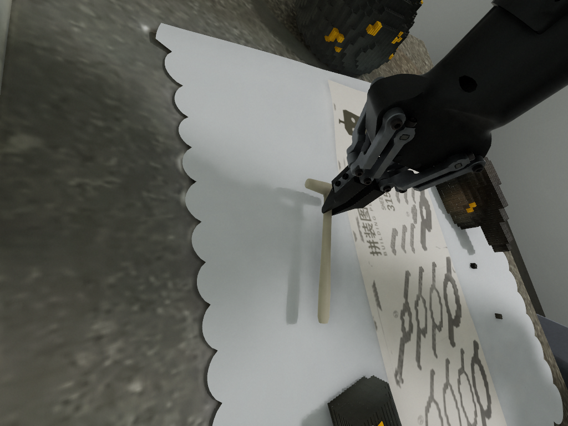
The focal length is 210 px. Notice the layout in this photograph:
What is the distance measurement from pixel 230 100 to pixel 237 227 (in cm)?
14.3

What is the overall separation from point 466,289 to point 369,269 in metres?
0.205

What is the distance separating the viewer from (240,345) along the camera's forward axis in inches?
6.92

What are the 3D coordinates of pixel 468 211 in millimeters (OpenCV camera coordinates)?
(301, -3, 344)

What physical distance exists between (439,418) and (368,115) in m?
0.336

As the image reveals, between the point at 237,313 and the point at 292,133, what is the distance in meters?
0.207

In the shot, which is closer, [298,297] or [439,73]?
[439,73]

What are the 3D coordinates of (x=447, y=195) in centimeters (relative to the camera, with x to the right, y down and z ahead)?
(27.8, -3.0, 35.8)

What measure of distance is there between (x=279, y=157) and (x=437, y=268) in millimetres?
280

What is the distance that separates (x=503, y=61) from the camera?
89 mm

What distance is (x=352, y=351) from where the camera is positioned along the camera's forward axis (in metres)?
0.218

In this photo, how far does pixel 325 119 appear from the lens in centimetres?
29.4

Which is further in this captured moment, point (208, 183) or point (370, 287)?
point (370, 287)

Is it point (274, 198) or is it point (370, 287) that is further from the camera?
point (370, 287)

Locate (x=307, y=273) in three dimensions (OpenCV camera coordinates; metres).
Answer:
(0.024, 0.063, 0.219)

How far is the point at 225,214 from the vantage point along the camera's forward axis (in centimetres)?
19.9

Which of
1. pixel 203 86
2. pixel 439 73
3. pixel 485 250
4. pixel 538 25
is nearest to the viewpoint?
pixel 538 25

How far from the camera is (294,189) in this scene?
240 millimetres

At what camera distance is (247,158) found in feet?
0.737

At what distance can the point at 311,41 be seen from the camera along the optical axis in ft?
1.026

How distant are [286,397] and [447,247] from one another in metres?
0.323

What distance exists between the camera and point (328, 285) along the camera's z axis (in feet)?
0.632

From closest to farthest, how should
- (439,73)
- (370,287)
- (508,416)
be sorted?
1. (439,73)
2. (370,287)
3. (508,416)
